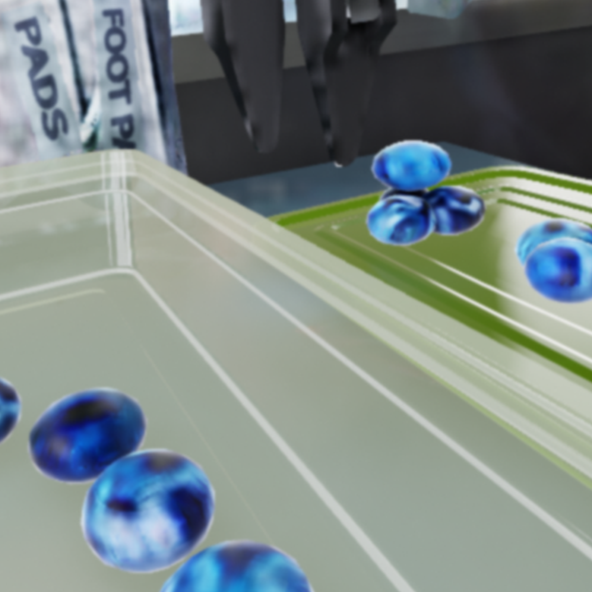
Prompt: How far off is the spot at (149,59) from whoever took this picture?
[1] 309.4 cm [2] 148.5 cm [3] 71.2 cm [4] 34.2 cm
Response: [4] 34.2 cm

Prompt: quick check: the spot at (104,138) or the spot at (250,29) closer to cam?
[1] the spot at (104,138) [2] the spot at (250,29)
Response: [2] the spot at (250,29)

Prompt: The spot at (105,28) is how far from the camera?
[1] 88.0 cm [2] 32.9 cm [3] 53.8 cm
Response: [2] 32.9 cm

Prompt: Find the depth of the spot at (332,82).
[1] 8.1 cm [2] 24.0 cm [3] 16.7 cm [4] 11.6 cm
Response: [3] 16.7 cm

